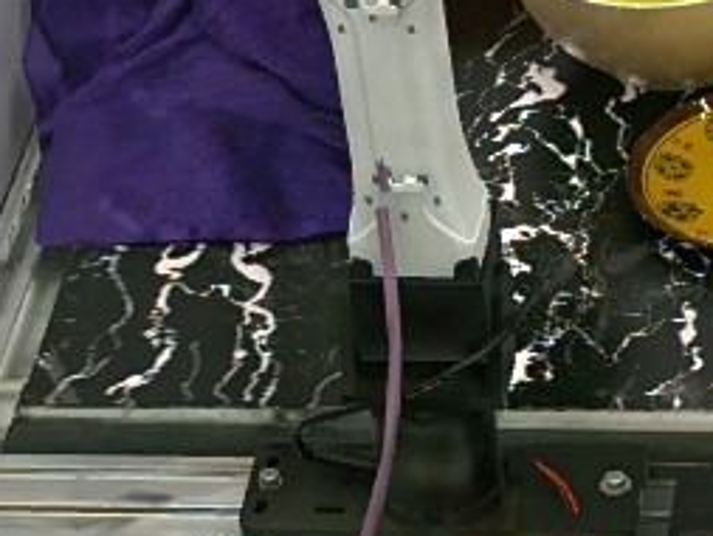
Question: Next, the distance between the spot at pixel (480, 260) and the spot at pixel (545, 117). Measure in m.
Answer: 0.38 meters

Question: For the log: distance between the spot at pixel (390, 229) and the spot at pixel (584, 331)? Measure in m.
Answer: 0.28 meters

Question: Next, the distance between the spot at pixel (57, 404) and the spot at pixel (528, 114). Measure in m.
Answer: 0.34 meters

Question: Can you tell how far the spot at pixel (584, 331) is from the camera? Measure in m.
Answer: 2.67 meters

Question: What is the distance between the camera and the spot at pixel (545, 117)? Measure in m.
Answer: 2.83 meters

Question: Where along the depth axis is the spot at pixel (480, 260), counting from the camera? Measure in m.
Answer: 2.46 meters

